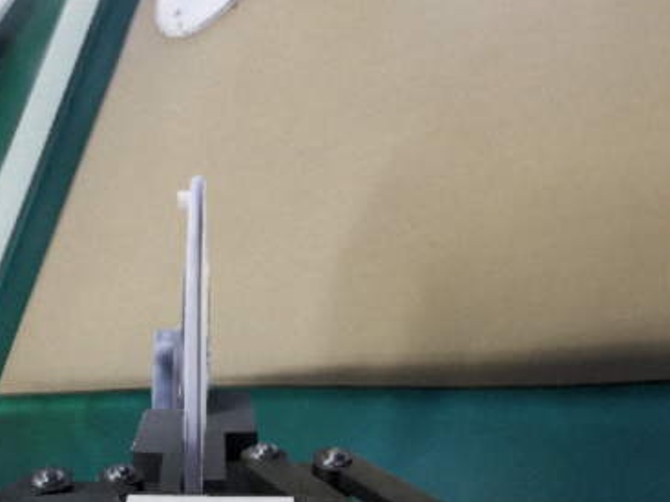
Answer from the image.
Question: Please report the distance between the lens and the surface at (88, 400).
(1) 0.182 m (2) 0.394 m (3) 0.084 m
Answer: 2

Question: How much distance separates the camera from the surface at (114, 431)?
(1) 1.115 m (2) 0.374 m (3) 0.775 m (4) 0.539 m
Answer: 2

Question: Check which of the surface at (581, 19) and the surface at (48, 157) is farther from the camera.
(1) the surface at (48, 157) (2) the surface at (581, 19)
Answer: 1

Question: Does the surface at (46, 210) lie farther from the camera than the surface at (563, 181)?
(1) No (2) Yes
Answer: 2

